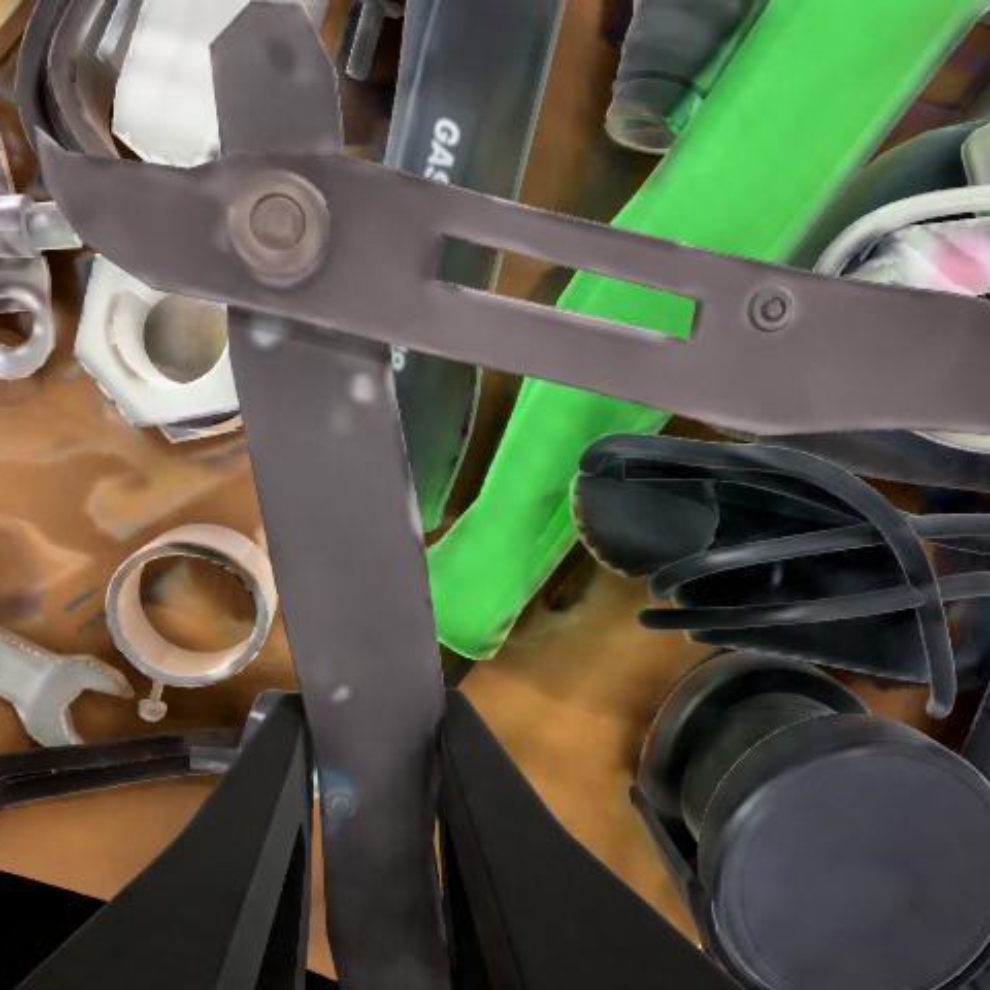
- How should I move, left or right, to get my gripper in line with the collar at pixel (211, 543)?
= left
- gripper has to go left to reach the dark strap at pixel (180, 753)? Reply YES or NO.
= YES.
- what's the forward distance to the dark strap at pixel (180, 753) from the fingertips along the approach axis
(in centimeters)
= 5
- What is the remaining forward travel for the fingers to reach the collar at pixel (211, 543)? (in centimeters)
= 6
